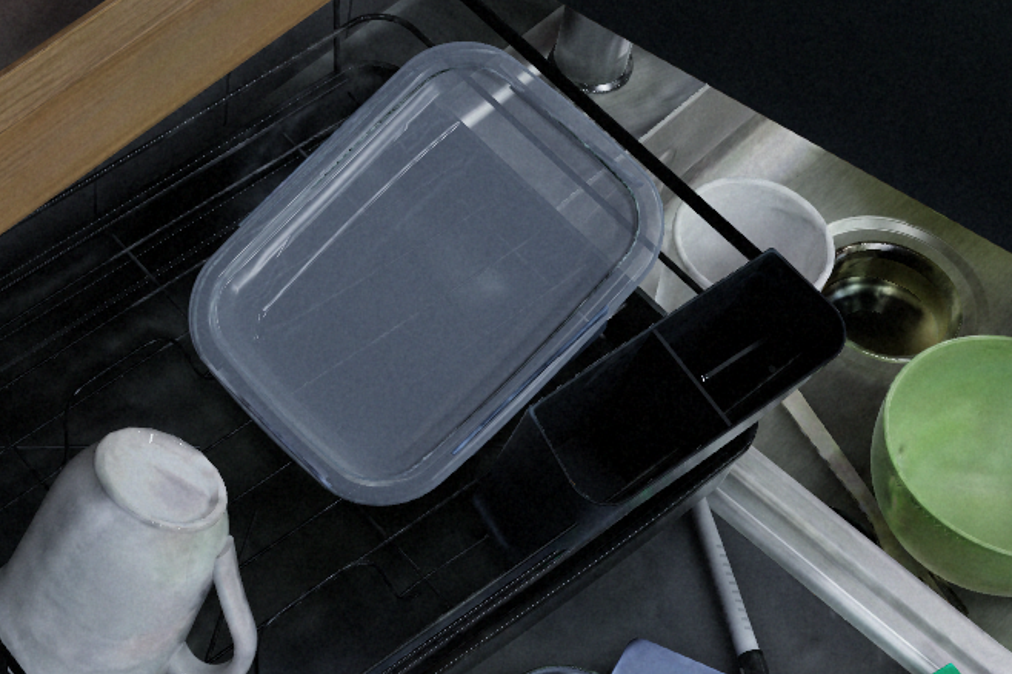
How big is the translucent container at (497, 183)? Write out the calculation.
Real size ≈ 20.8 cm
Edges: (263, 430), (587, 117)
Size in pixels = √((587 - 263)² + (430 - 117)²) = 450 px
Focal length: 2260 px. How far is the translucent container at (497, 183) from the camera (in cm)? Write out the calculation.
Depth = focal length × real size / size in pixels = 2260 × 20.8 / 450 = 104.5 cm
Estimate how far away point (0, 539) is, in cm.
107.6
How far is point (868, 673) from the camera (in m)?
1.062
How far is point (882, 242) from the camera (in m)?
1.387
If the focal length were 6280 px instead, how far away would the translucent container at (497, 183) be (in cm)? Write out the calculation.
Depth = focal length × real size / size in pixels = 6280 × 20.8 / 450 = 290.3 cm
